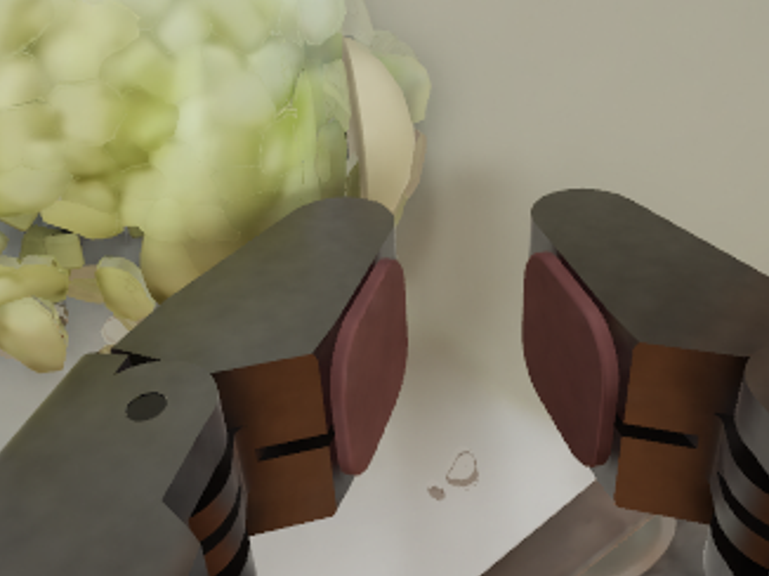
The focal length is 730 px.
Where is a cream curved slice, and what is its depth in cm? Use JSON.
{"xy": [376, 131], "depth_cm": 15.8}
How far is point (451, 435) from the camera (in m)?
0.232
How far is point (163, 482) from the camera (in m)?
0.080
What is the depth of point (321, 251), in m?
0.124
